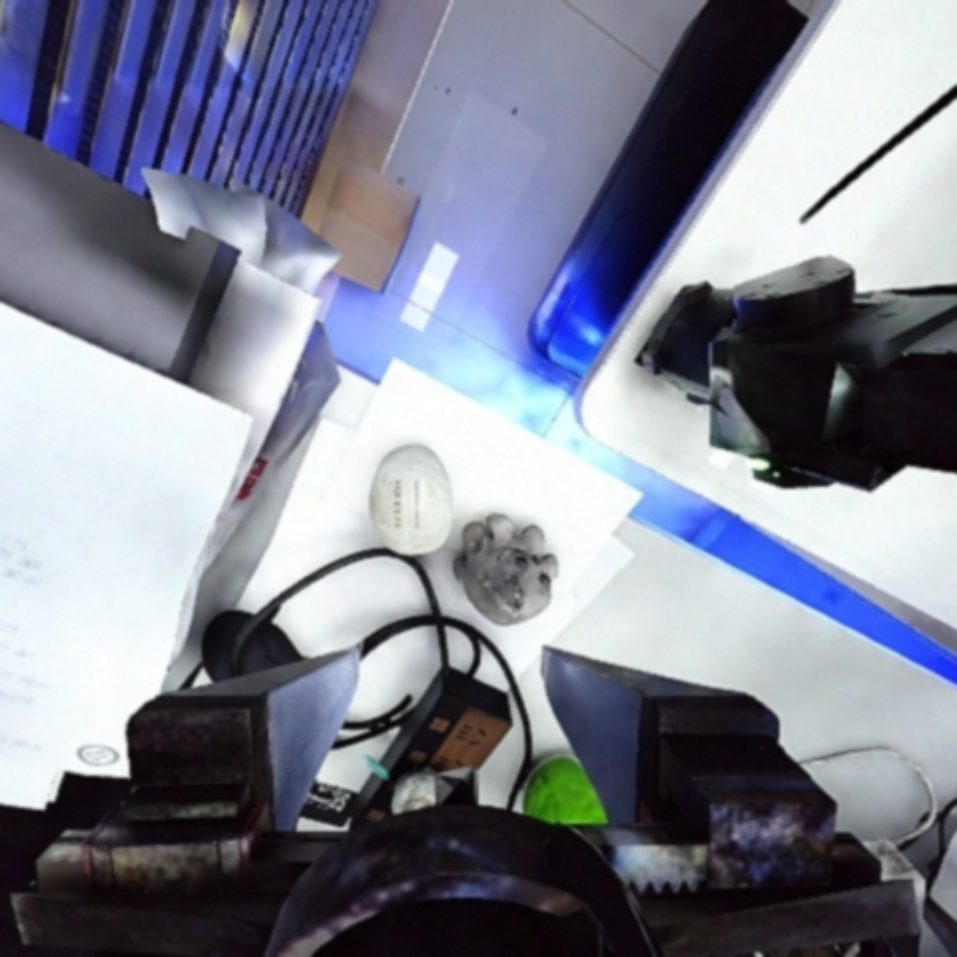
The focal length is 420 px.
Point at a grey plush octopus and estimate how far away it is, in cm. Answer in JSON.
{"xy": [501, 569], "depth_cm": 27.9}
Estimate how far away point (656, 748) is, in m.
0.093
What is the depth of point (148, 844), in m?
0.082
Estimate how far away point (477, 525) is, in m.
0.316
